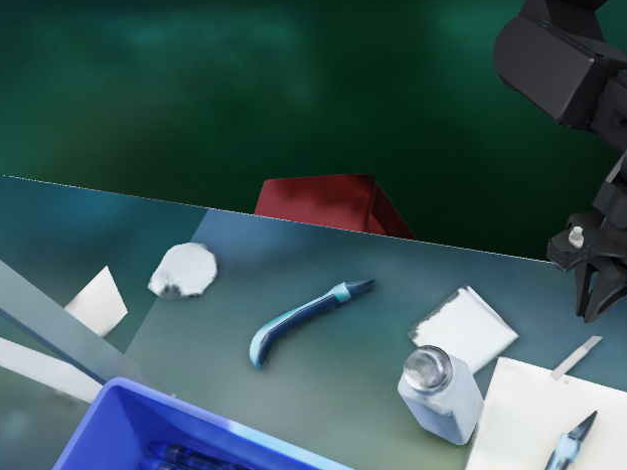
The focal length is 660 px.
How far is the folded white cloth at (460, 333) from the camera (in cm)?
83.4
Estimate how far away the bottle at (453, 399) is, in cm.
70.8
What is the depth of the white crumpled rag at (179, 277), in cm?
101.5
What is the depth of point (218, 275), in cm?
100.4
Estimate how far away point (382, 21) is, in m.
2.523
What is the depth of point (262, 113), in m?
2.443
